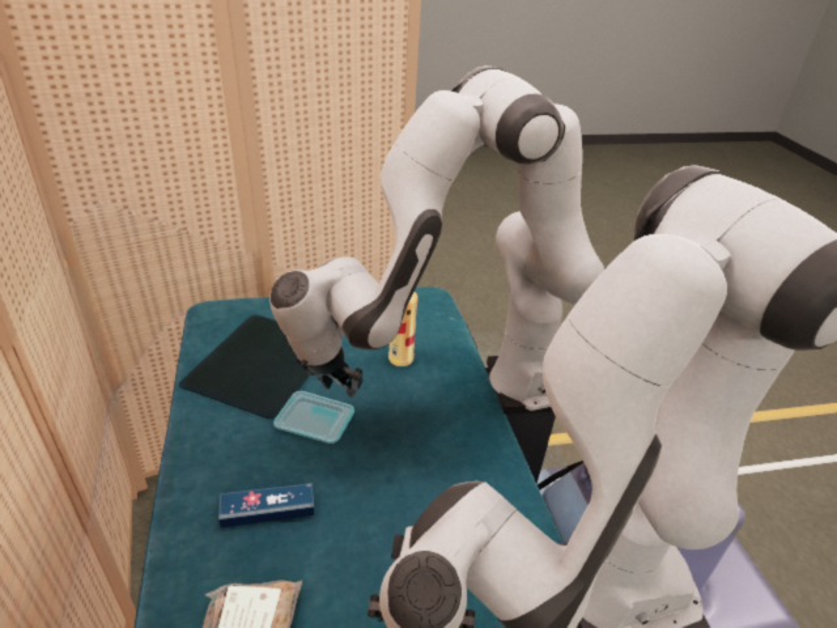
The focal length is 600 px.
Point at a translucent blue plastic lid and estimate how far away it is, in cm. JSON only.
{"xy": [297, 411], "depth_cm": 127.6}
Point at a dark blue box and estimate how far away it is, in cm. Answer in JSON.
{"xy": [287, 508], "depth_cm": 105.5}
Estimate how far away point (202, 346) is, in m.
1.433
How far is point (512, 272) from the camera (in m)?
1.211
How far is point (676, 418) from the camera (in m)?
0.691
